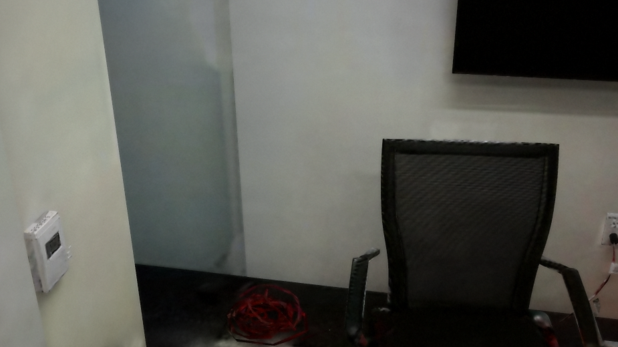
If you measured straight from the chair seen at (446, 334) to the point at (583, 193) with a ruler, what would you get, in meters? Round it. Answer in a sentence.

The real-world distance between the chair seen at (446, 334) and the point at (583, 193) is approximately 0.8 m.

What distance is the chair seen at (446, 334) from the camera at, in meters? Round it. Answer in a sentence.

The chair seen at (446, 334) appears at a camera distance of 2.0 m.

What's the camera's distance to the point at (568, 254), in meters? Round it. Answer in a sentence.

In camera coordinates, the point at (568, 254) has a depth of 2.6 m.

Measure the straight-line distance from the point at (568, 254) to the point at (85, 205). (in meters) Round it. Answer in a sentence.

The vector from the point at (568, 254) to the point at (85, 205) has a length of 1.8 m.

What distance separates the point at (526, 230) from the camera, in meters? Round it. Answer in a sentence.

In this image, the depth of the point at (526, 230) is roughly 2.0 m.

Is the point at (552, 282) further back in the scene than the point at (85, 205)?

yes

Is the point at (583, 193) located more distant from the camera compared to the point at (466, 273)?

yes

Compute the depth of the point at (580, 116) in camera coordinates. (in meters) Round it. Answer in a sentence.

The point at (580, 116) has a depth from the camera of 2.4 m.

